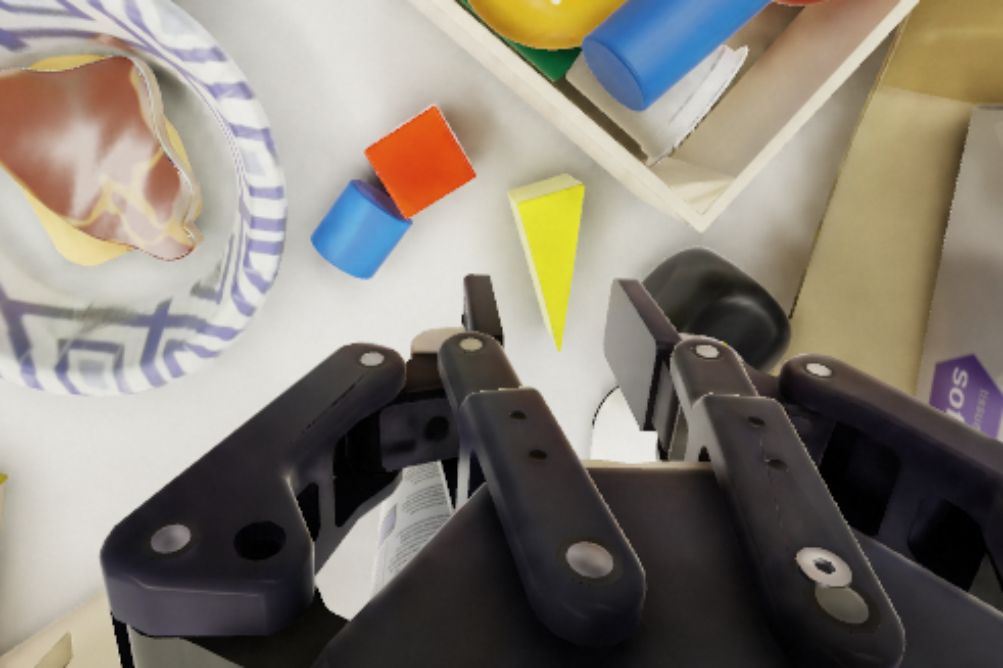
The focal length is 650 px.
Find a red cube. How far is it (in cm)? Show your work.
Location: (438, 158)
Opposite edges: (384, 184), (456, 139)
Span in pixels = sqrt((456 - 384)^2 + (184 - 139)^2) = 85 px
Physical span: about 3.0 cm
Distance from the camera = focal length * physical span / span in pixels = 650 * 3.0 / 85 = 22.9 cm
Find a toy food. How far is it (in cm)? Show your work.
Location: (37, 129)
Opposite edges: (26, 190), (167, 132)
Span in pixels = sqrt((167 - 26)^2 + (190 - 132)^2) = 152 px
Physical span: about 5.5 cm
Distance from the camera = focal length * physical span / span in pixels = 650 * 5.5 / 152 = 23.5 cm
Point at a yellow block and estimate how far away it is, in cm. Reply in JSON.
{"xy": [536, 211], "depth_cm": 23.3}
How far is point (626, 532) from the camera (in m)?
0.082
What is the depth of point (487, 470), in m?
0.087
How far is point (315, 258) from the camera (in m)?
0.268
